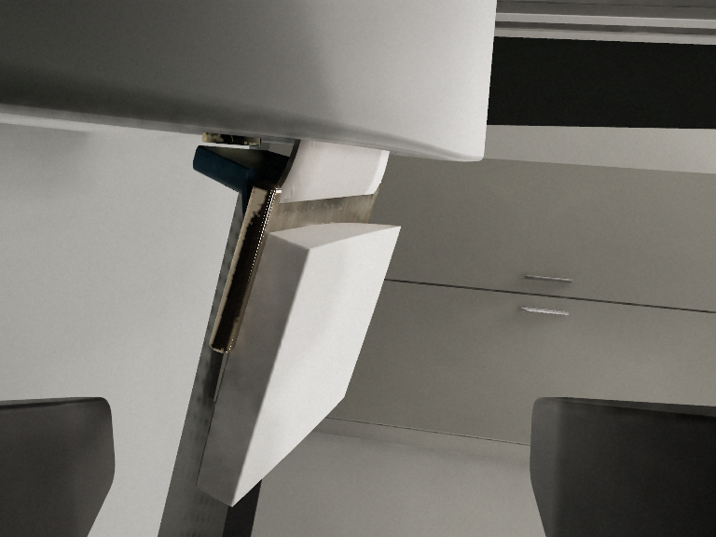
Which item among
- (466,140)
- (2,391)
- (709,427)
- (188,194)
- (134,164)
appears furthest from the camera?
(188,194)

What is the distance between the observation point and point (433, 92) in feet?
0.377

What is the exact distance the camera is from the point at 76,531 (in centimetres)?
8.6

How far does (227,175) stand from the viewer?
90 mm

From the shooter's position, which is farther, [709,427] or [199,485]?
[199,485]

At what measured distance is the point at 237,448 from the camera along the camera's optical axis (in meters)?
0.088

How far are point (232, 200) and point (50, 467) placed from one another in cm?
28.6

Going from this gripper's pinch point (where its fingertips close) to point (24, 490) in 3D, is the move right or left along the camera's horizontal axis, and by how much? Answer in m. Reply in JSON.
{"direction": "left", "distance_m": 0.027}

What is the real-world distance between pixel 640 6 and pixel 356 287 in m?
0.434

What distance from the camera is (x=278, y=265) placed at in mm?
84

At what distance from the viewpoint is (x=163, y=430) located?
1.034 feet

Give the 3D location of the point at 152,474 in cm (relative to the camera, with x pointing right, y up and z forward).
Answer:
(-7.8, -7.8, 30.9)

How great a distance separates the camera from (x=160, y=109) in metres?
0.038

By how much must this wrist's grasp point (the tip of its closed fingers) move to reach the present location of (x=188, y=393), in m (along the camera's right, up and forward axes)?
(-0.066, -0.032, 0.237)

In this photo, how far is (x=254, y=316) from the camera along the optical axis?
0.279 feet

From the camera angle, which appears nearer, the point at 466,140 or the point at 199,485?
the point at 199,485

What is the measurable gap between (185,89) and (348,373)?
0.092 m

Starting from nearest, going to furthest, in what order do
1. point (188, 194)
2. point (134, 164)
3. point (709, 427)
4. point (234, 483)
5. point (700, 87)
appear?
point (709, 427) → point (234, 483) → point (134, 164) → point (188, 194) → point (700, 87)

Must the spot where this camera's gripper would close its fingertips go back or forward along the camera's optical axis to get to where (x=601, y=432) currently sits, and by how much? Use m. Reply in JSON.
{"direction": "back", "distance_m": 0.027}

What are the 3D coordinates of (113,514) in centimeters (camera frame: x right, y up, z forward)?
(-8.5, -8.5, 28.3)

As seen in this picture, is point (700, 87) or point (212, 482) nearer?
point (212, 482)

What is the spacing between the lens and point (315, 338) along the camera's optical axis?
104mm

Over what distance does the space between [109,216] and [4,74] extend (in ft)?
0.803

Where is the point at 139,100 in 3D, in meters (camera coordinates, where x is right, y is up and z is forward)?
(-0.010, 0.007, 0.035)

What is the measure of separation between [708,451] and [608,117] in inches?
23.59

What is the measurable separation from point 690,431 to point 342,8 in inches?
1.63

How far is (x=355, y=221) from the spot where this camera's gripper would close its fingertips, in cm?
3.4
